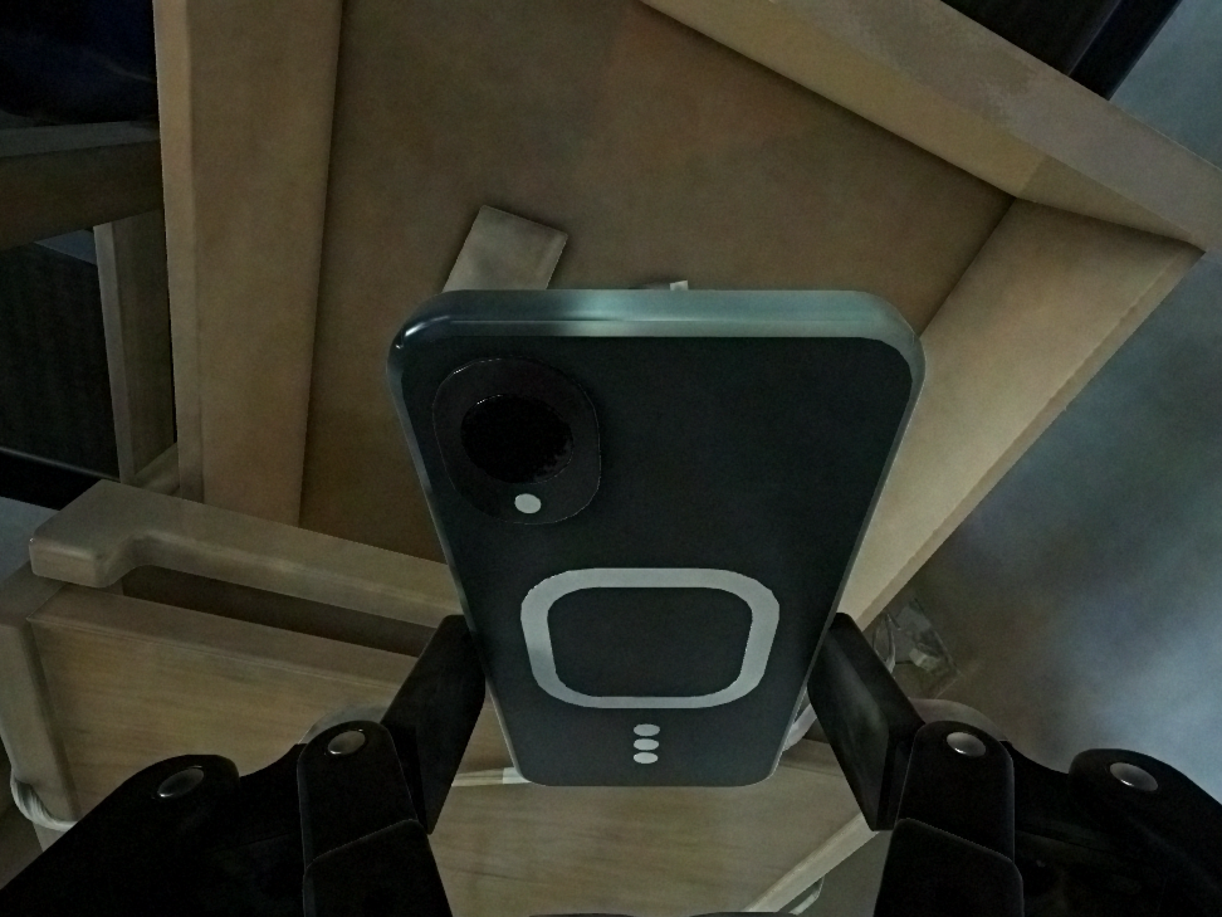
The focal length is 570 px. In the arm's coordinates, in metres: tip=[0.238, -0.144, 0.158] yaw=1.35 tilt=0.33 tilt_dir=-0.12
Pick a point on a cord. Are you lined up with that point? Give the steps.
Cord: at (28, 801)
Spot straight below the gripper: (626, 310)
Gap right in the picture ≈ -0.258 m
Gap up in the picture ≈ -0.144 m
Picture right, in the arm's axes = (cos(yaw), sin(yaw)) = (cos(1.35), sin(1.35)) = (0.219, 0.976)
Picture up, in the arm's axes = (-sin(yaw), cos(yaw)) = (-0.976, 0.219)
Move = gap right × picture right + gap up × picture up = -0.258 × (0.219, 0.976) + (-0.144) × (-0.976, 0.219) = (0.084, -0.283) m
Goal = tip + move = (0.238, -0.144) + (0.084, -0.283) = (0.322, -0.427) m
Length of the move = √(0.084² + (-0.283)²) = 0.295 m
Lined up (within 0.02 m)? 0.295 ≥ 0.02, so no
